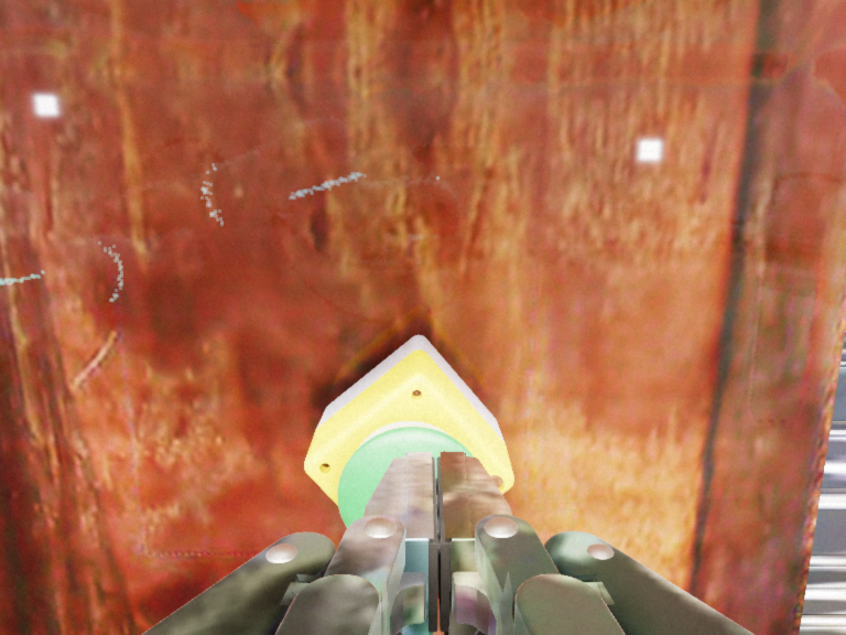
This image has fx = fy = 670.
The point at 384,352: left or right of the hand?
Left!
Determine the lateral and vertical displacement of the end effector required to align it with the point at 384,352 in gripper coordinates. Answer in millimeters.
The sideways and vertical offset from the gripper's axis to the point at 384,352 is 23 millimeters to the left and 27 millimeters down.
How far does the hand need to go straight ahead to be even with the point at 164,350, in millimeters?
Approx. 195 millimeters.
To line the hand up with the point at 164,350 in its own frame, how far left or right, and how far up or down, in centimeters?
Move the gripper 13.8 centimeters to the left and 2.5 centimeters down.
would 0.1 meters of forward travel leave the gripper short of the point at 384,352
Yes.
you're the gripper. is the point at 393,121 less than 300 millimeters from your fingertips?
Yes.
